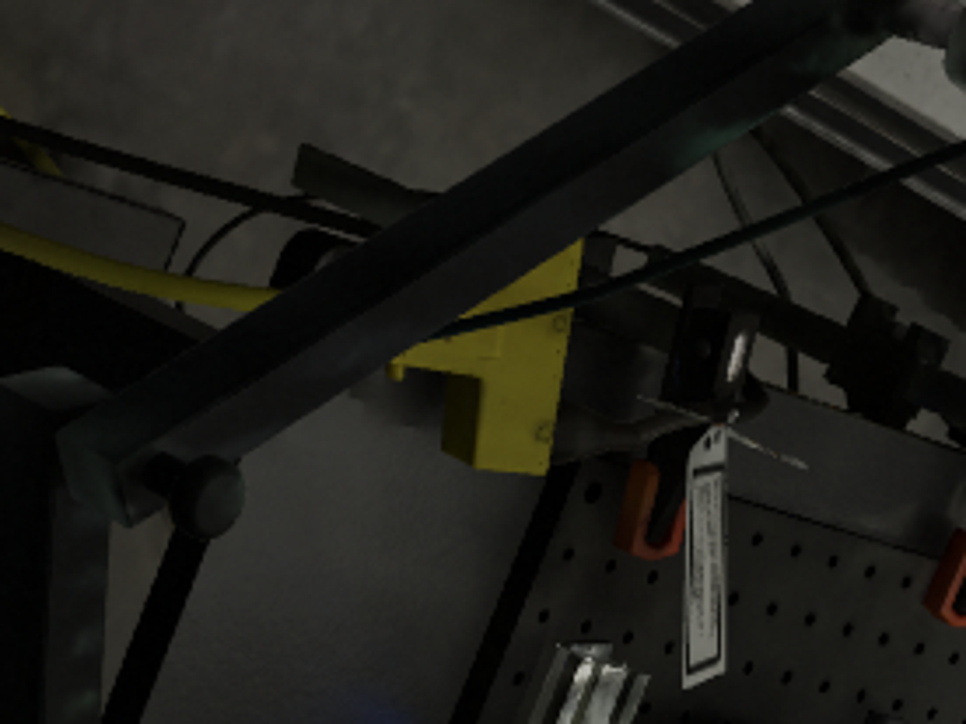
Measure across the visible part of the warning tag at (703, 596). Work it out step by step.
Real span ≈ 9.2 cm
Edges: (703, 438), (703, 682)
Span in pixels = 682 - 438 = 244 px
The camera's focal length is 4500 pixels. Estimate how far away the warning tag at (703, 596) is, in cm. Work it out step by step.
Distance from the camera = focal length · real span / span in pixels = 4500 · 9.2 / 244 = 169.7 cm
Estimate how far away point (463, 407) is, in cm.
160.2
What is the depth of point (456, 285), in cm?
112.4
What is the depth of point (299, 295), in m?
1.110
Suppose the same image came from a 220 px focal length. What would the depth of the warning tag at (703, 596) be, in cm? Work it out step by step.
Distance from the camera = focal length · real span / span in pixels = 220 · 9.2 / 244 = 8.3 cm
